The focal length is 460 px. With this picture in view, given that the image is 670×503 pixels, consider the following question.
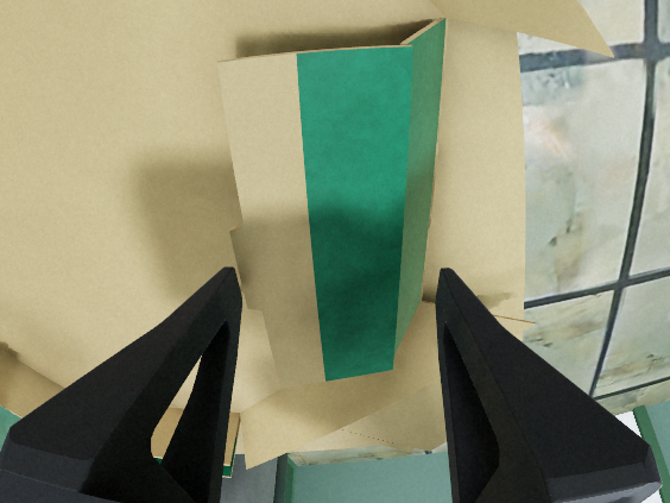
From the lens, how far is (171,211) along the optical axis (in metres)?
0.17

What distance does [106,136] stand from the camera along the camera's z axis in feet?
0.50

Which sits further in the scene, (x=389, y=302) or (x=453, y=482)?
(x=389, y=302)

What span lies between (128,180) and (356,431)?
217mm

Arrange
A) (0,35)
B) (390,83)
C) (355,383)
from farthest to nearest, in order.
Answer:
(355,383) > (0,35) > (390,83)

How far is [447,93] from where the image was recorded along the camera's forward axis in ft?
0.46

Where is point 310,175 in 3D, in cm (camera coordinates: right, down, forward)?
(-0.6, -1.9, 11.4)

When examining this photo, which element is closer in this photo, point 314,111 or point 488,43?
point 314,111

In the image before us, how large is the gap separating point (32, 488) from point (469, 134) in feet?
0.50

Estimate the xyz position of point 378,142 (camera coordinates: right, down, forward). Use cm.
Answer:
(1.0, -2.7, 11.1)

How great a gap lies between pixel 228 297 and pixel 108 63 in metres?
0.09

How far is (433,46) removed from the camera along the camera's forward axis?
11.7 cm

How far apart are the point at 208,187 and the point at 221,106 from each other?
0.03 m

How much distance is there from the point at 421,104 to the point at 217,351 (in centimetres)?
8.6

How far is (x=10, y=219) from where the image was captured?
17.9 cm

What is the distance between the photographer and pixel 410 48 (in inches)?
3.78

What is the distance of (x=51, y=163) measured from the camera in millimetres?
160

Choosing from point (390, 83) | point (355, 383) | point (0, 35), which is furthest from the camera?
point (355, 383)

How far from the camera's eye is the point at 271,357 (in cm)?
23.0

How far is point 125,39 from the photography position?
129mm

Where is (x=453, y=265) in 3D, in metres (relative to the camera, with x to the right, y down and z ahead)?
(0.050, 0.006, 0.192)

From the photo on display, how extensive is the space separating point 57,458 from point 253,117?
7.9 cm

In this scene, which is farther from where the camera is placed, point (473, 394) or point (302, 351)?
point (302, 351)
